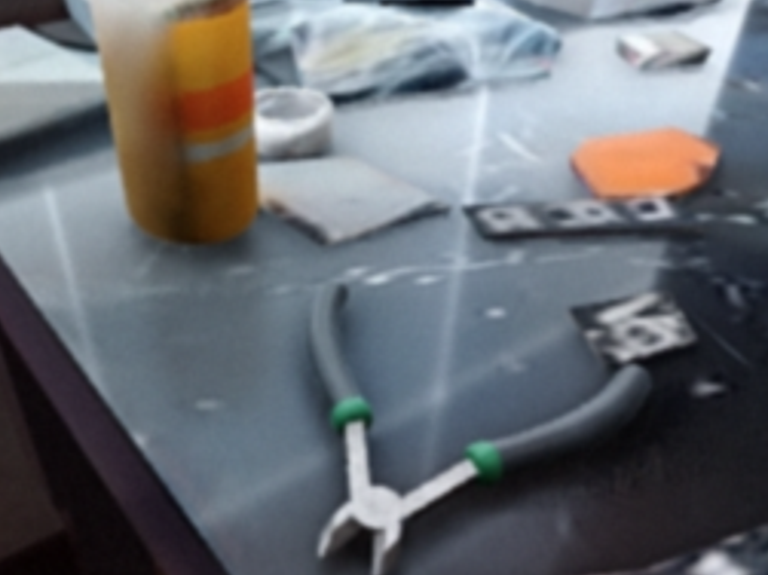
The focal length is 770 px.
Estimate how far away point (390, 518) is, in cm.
19.0
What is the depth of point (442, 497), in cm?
19.7
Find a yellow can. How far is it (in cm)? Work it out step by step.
Position in the image: (175, 166)
Opposite edges: (107, 98), (253, 91)
Apparent span = √((253 − 107)² + (98 − 91)²) = 146 px
True span ≈ 5.1 cm
Distance from the camera = focal length × true span ÷ apparent span = 770 × 5.1 ÷ 146 = 26.9 cm
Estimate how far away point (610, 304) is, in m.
0.264
